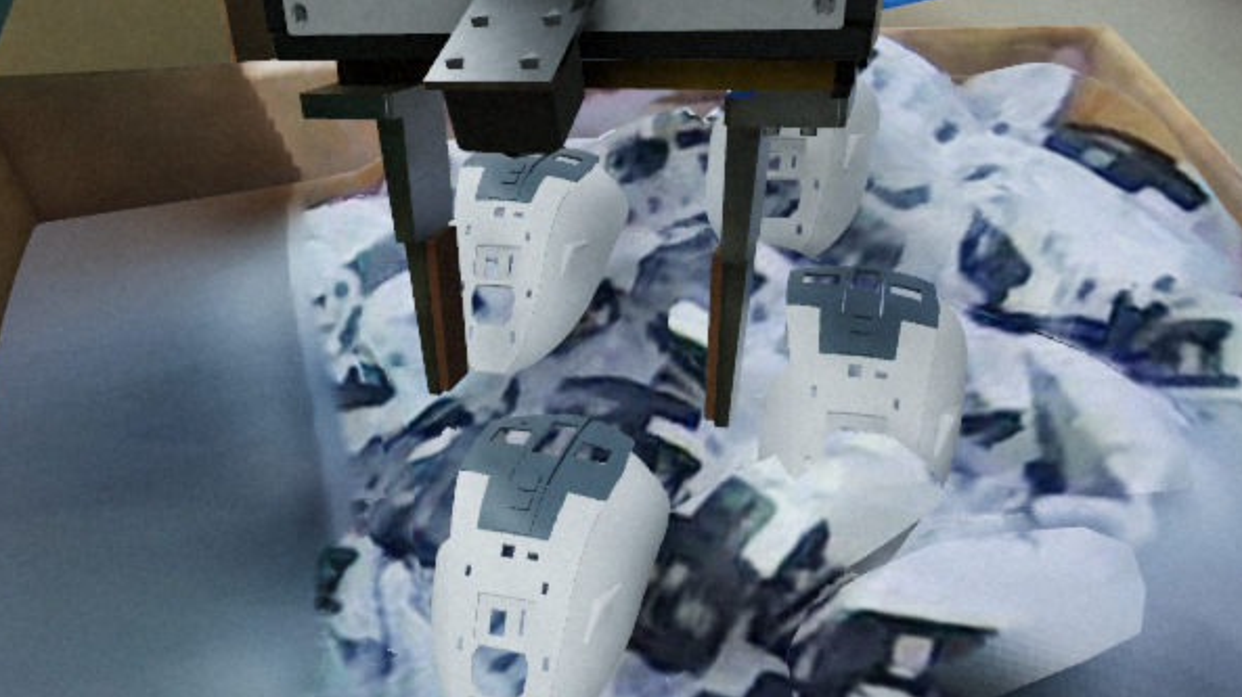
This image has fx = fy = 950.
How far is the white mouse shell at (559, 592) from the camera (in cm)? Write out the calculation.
Physical span ~ 6.5 cm
Edges: (437, 552), (636, 618)
Span in the image = sqrt((636 - 437)**2 + (618 - 552)**2) = 210 px
Depth = focal length * physical span / span in the image = 950 * 6.5 / 210 = 29.4 cm
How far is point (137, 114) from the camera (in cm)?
44.3
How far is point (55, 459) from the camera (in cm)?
38.6
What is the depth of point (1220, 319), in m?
0.337
